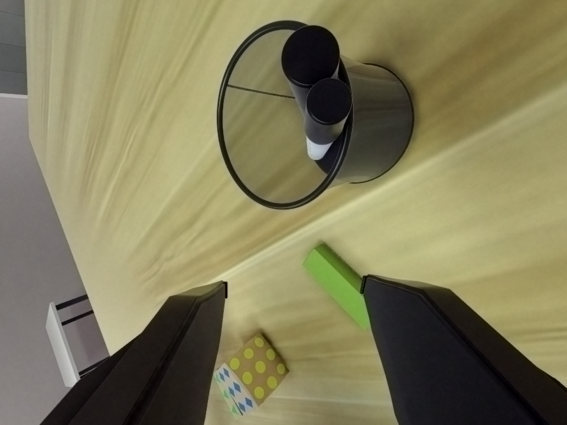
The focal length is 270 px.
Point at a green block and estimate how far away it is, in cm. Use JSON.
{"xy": [352, 298], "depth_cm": 21.8}
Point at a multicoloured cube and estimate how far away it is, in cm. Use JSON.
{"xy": [256, 378], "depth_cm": 29.0}
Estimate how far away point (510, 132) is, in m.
0.146
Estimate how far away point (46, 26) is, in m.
0.648
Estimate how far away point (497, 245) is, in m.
0.160
